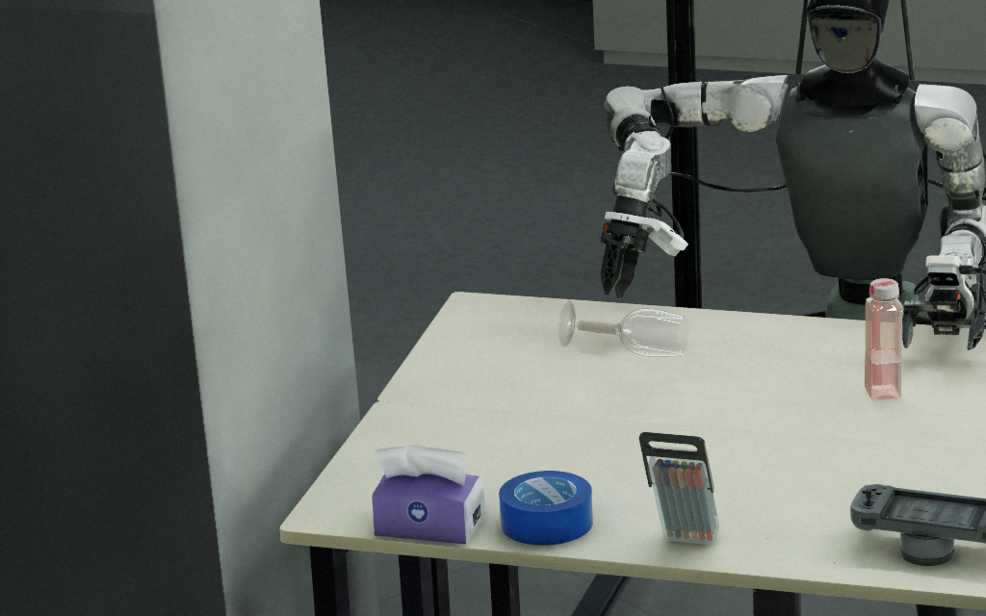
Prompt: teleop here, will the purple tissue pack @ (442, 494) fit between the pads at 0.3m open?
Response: yes

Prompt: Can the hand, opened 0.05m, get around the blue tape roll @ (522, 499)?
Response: no

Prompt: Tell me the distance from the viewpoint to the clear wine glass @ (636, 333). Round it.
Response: ~4.4m

